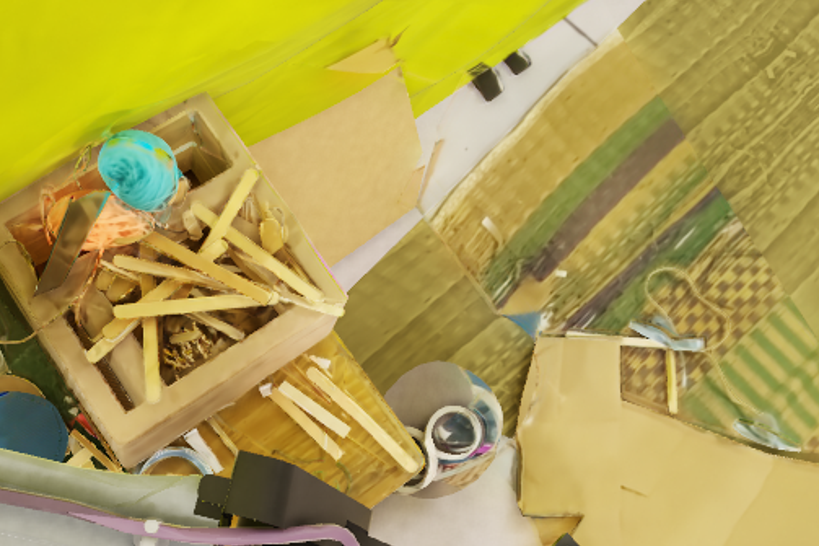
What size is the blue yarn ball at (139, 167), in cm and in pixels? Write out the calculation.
Actual span ≈ 6.4 cm
Endpoints: (109, 137), (174, 201)
Span in pixels = √((174 − 109)² + (201 − 137)²) = 91 px
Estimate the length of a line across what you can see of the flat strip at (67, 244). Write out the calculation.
Actual span ≈ 8.0 cm
Endpoints: (43, 293), (95, 189)
Span in pixels = √((95 − 43)² + (293 − 189)²) = 116 px
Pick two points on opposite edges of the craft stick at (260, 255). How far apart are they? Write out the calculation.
Actual span ≈ 8.5 cm
Endpoints: (226, 231), (322, 301)
Span in pixels = √((322 − 226)² + (301 − 231)²) = 119 px
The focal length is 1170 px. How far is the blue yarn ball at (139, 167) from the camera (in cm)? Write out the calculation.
Depth = focal length × actual span / span in pixels = 1170 × 6.4 / 91 = 82.3 cm
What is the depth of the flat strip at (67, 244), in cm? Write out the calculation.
Depth = focal length × actual span / span in pixels = 1170 × 8.0 / 116 = 80.7 cm
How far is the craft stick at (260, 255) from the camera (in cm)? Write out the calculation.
Depth = focal length × actual span / span in pixels = 1170 × 8.5 / 119 = 83.6 cm
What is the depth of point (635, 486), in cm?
117.0
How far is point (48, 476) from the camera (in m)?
0.478
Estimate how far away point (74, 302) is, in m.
0.802
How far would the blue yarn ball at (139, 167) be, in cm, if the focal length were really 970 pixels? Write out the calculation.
Depth = focal length × actual span / span in pixels = 970 × 6.4 / 91 = 68.2 cm
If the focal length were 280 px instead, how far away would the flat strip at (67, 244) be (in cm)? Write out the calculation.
Depth = focal length × actual span / span in pixels = 280 × 8.0 / 116 = 19.3 cm
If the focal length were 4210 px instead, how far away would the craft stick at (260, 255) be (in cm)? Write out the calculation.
Depth = focal length × actual span / span in pixels = 4210 × 8.5 / 119 = 300.7 cm
